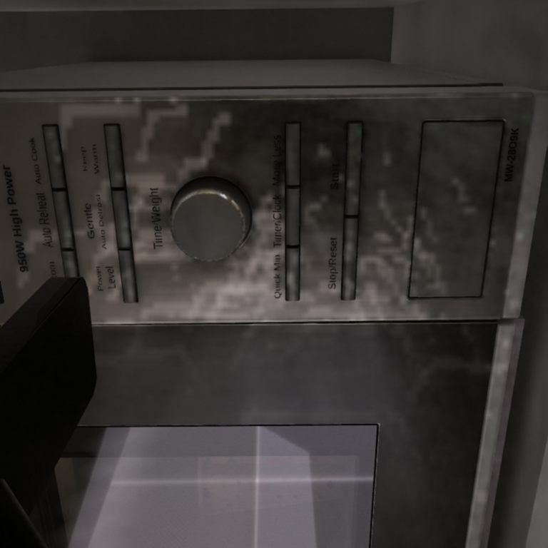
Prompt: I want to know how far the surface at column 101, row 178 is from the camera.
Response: Approximately 8 in.

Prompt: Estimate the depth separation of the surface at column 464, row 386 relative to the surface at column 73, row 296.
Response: Approximately 6 in.

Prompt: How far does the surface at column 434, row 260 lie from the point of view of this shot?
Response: Approximately 9 in.

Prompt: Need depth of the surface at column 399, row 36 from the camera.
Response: Approximately 20 in.

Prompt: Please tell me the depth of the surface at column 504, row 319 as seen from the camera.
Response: Approximately 9 in.

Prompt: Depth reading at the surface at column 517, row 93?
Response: Approximately 8 in.

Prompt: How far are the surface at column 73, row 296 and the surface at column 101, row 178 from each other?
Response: Approximately 5 in.

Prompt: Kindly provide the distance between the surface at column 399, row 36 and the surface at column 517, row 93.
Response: Approximately 13 in.

